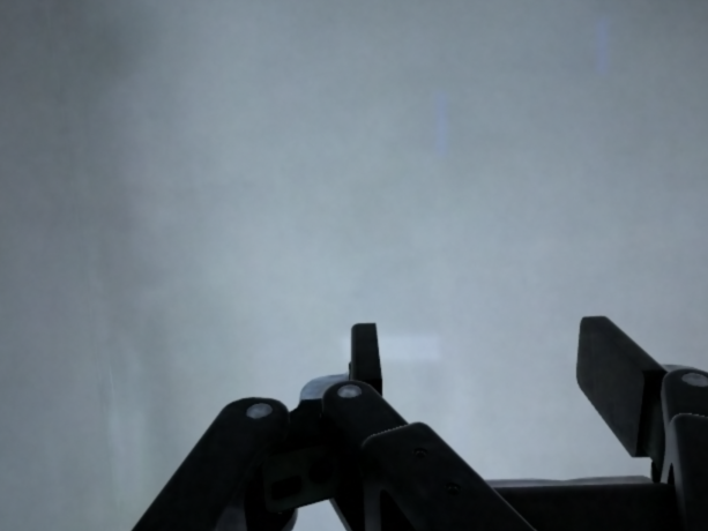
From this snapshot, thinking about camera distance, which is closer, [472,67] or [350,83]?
[472,67]

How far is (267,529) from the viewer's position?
0.11 metres

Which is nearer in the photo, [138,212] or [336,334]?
[336,334]

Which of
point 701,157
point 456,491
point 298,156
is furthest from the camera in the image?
point 298,156

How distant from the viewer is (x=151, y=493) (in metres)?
0.85

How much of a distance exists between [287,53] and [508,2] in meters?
0.26

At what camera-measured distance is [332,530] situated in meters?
0.76

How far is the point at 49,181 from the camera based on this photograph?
763 mm

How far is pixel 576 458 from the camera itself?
64.3 cm

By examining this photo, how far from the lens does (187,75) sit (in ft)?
2.41

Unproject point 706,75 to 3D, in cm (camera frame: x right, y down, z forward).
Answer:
(34.8, -18.8, 55.6)

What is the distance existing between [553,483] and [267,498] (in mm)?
55

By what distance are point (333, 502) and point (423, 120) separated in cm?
57.7

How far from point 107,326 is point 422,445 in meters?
0.83

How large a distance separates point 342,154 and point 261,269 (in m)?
0.19

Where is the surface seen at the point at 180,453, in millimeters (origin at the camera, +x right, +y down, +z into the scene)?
(-254, 275, 819)

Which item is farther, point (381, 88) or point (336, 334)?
point (336, 334)

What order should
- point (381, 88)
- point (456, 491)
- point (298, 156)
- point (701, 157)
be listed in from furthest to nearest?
point (298, 156)
point (381, 88)
point (701, 157)
point (456, 491)

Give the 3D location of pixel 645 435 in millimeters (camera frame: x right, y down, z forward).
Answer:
(66, 39, 128)

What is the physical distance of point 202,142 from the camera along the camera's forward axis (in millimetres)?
740

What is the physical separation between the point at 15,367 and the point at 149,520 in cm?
73.8

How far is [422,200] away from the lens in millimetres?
660

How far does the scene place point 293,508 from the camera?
11.4cm
